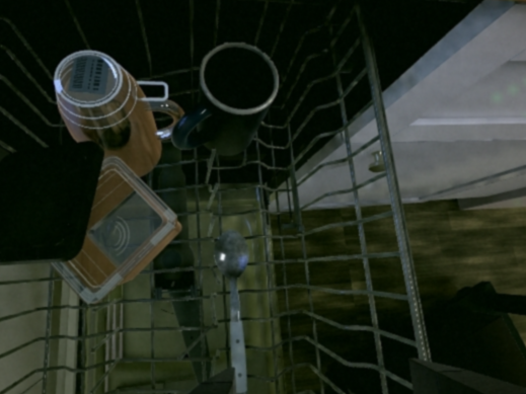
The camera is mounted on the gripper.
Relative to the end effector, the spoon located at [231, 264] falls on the left.
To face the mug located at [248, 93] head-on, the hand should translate 3 cm left and 20 cm up.
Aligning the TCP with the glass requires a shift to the left.
